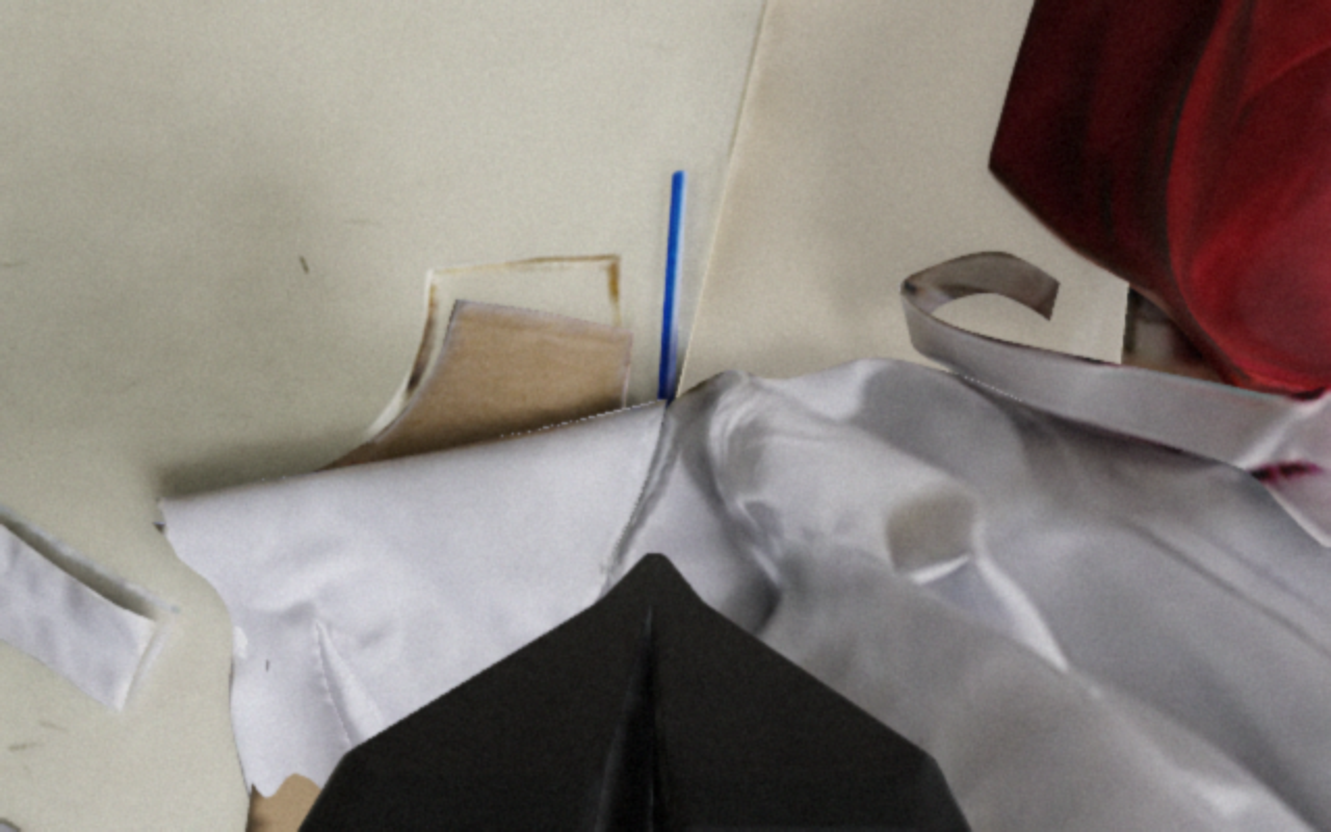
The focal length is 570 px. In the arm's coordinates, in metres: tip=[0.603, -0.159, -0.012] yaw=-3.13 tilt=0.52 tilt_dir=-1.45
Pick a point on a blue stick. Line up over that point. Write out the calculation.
Blue stick: at (672, 342)
Where the gripper would land: (672, 559)
Gap right in the image ~ -0.001 m
Gap up in the image ~ 0.077 m
Image right, in the arm's axes = (cos(yaw), sin(yaw)) = (cos(-3.13), sin(-3.13)) = (-1.000, -0.012)
Image up, in the arm's axes = (-sin(yaw), cos(yaw)) = (0.012, -1.000)
Move = gap right * image right + gap up * image up = -0.001 * (-1.000, -0.012) + 0.077 * (0.012, -1.000) = (0.002, -0.077) m
Goal = tip + move = (0.603, -0.159) + (0.002, -0.077) = (0.605, -0.236) m
Length of the move = sqrt(0.002**2 + (-0.077)**2) = 0.077 m
Lined up before moving (within 0.02 m)? 0.077 >= 0.02, so no
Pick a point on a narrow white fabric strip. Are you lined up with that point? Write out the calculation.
Narrow white fabric strip: at (113, 645)
Where the gripper would land: (672, 559)
Gap right in the image ~ -0.198 m
Gap up in the image ~ -0.033 m
Image right, in the arm's axes = (cos(yaw), sin(yaw)) = (cos(-3.13), sin(-3.13)) = (-1.000, -0.012)
Image up, in the arm's axes = (-sin(yaw), cos(yaw)) = (0.012, -1.000)
Move = gap right * image right + gap up * image up = -0.198 * (-1.000, -0.012) + (-0.033) * (0.012, -1.000) = (0.198, 0.035) m
Goal = tip + move = (0.603, -0.159) + (0.198, 0.035) = (0.801, -0.124) m
Length of the move = sqrt(0.198**2 + 0.035**2) = 0.201 m
Lined up (within 0.02 m)? 0.201 >= 0.02, so no
